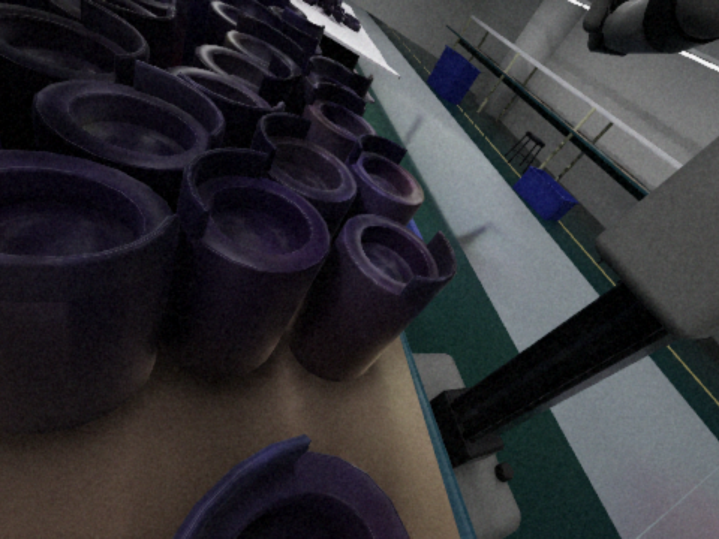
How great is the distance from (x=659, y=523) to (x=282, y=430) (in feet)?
6.219

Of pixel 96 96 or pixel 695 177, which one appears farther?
pixel 695 177

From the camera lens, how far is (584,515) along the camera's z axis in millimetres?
1063

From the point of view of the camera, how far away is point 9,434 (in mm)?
71

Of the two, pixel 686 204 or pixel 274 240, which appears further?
pixel 686 204

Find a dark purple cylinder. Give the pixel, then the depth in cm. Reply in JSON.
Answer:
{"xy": [68, 324], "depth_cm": 5.1}

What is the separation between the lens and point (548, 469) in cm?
113.1

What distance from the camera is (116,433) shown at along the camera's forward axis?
7.7 centimetres

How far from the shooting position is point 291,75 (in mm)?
122

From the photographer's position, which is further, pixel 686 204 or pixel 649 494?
pixel 649 494

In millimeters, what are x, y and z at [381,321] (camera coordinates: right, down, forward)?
(6, 13, 83)

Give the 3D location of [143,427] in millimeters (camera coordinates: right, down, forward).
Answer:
(-46, 34, 79)

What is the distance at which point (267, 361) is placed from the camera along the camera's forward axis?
3.97 inches

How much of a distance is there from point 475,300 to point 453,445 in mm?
1010

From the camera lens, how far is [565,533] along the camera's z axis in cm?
98.9

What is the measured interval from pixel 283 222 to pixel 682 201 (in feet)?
1.591

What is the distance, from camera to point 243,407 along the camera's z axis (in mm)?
90

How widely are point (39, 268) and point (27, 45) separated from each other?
81 millimetres
